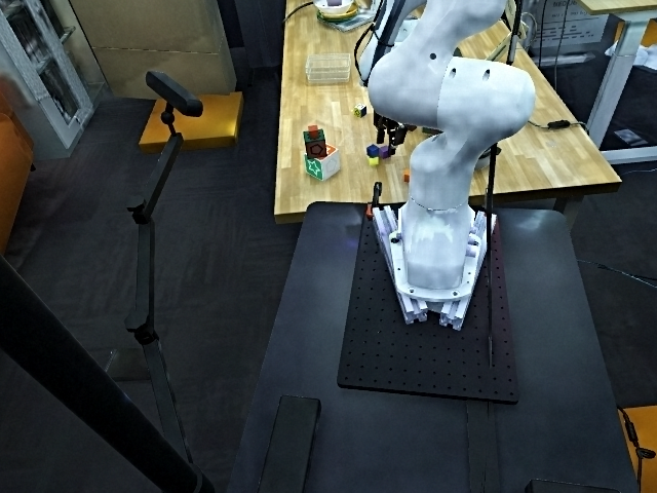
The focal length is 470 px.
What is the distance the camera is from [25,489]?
154.4 cm

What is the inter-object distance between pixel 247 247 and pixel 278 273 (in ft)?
0.77

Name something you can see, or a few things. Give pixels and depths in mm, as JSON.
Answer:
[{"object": "clear box", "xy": [320, 64], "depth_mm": 1655}, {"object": "multicoloured puzzle cube", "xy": [315, 151], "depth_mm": 1245}]

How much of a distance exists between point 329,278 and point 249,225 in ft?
4.47

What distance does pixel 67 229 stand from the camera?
2.40m

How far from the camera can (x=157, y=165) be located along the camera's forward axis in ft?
2.84

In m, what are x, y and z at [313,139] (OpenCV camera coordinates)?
(-0.039, -0.280, 1.229)

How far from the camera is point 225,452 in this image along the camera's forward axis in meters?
1.56

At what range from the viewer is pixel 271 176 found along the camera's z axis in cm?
255.1

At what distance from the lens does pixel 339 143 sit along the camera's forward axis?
142.0cm

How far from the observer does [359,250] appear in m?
1.03

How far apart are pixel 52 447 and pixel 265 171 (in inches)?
61.82

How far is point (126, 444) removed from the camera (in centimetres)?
38.8

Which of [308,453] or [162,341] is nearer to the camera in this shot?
[308,453]

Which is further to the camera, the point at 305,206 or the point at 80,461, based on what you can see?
the point at 80,461

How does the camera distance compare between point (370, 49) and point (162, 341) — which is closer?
point (370, 49)

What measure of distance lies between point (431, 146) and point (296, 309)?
0.42 m

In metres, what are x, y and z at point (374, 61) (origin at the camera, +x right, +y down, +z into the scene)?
(0.099, -0.400, 1.009)
